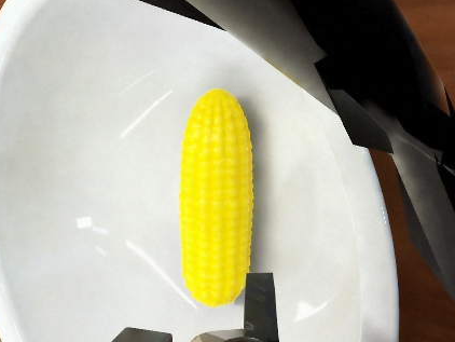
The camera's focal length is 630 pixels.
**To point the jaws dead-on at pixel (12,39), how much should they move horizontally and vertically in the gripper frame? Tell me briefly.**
125 mm to the left and 65 mm up.

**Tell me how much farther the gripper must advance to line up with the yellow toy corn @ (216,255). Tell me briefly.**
Around 77 mm to go.

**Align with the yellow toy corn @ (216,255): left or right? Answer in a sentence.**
It's left for the yellow toy corn @ (216,255).

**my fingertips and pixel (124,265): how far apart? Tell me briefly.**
Around 162 mm to pixel (124,265).

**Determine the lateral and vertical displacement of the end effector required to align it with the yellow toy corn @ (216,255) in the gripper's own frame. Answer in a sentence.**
It's 44 mm to the left and 17 mm down.

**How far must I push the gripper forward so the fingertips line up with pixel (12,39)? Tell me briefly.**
94 mm from the fingertips.

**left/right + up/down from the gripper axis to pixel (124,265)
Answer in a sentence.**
To line the gripper up with pixel (124,265) in its own frame, it should move 91 mm to the left and 43 mm down.

